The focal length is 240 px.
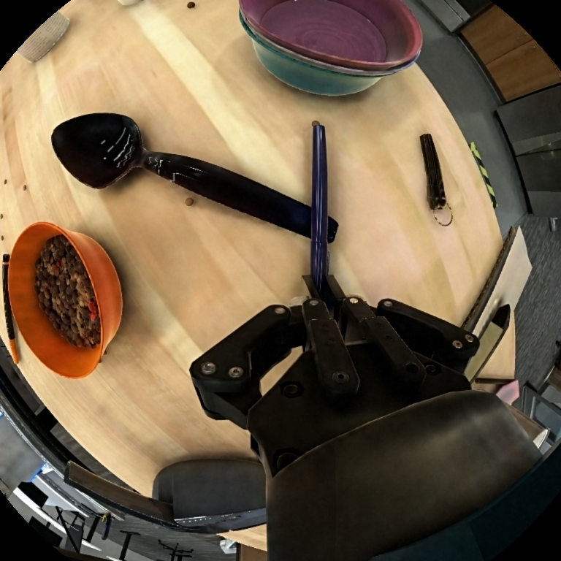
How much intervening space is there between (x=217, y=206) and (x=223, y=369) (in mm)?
117

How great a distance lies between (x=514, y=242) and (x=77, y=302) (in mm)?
415

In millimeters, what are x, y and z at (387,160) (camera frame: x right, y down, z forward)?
(82, -93, 157)

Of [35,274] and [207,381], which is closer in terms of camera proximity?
[207,381]

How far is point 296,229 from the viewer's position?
0.16 m

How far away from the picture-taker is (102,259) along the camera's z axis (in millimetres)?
139

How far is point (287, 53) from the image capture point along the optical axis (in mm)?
90

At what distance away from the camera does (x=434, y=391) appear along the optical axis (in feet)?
0.22

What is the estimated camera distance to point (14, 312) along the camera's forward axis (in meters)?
0.11

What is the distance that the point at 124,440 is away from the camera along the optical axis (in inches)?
7.83

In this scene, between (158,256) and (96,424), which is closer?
(158,256)

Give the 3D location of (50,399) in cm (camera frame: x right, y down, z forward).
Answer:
(-30.1, 15.6, 18.4)

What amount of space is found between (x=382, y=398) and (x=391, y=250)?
133 millimetres

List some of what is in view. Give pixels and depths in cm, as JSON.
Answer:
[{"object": "orange bowl", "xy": [23, 269], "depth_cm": 12.0}, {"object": "black spoon", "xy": [106, 159], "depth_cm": 13.7}, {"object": "stacked bowls", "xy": [305, 60], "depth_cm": 9.1}]

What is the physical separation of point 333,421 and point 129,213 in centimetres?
18.4

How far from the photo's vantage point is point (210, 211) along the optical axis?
15.8 cm

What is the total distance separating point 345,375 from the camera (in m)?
0.07

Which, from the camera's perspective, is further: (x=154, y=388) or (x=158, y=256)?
(x=154, y=388)
